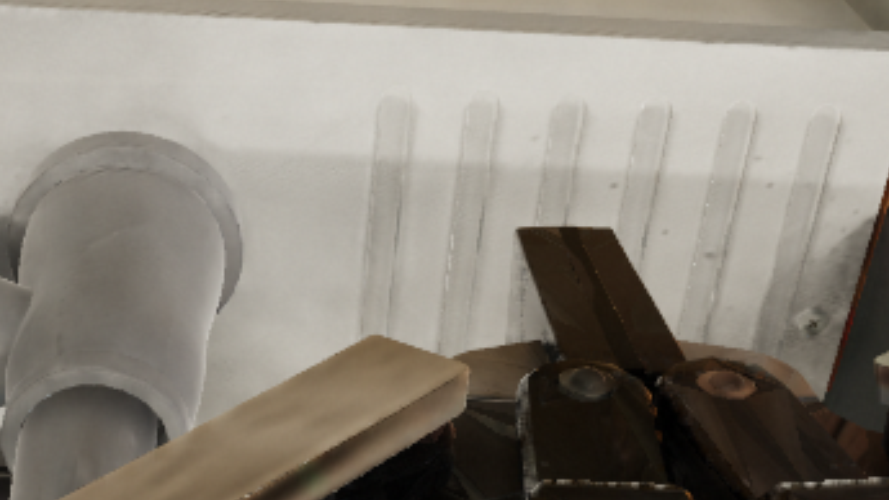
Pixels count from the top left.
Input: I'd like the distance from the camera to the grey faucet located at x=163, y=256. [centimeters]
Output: 27.7
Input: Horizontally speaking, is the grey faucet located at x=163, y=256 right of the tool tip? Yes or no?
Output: No.
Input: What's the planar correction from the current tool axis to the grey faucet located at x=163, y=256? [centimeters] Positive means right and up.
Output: (-5.6, -3.7)
